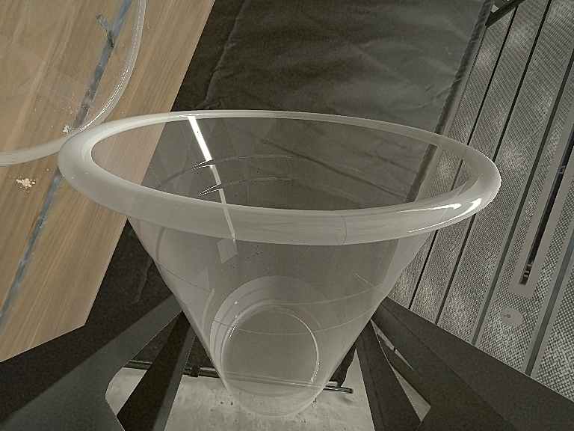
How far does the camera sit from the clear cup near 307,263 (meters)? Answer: 0.028
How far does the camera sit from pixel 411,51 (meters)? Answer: 0.718
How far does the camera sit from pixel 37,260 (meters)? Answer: 0.355
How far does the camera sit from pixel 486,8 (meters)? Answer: 0.736
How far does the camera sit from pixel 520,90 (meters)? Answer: 1.252
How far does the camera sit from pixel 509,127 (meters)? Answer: 1.235
